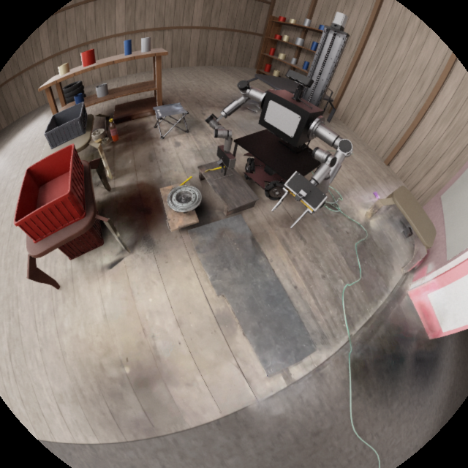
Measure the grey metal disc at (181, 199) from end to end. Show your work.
Physical span ~ 21.3 cm
Edges: (166, 199), (201, 199)
Span in the image = 201 - 166 = 35 px
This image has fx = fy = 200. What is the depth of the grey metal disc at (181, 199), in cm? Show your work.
Depth = focal length * physical span / span in the image = 200 * 21.3 / 35 = 121.7 cm
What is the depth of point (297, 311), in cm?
101.7
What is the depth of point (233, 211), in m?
1.266
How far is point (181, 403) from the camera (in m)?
0.679
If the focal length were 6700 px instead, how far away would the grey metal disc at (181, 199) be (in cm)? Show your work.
Depth = focal length * physical span / span in the image = 6700 * 21.3 / 35 = 4077.4 cm
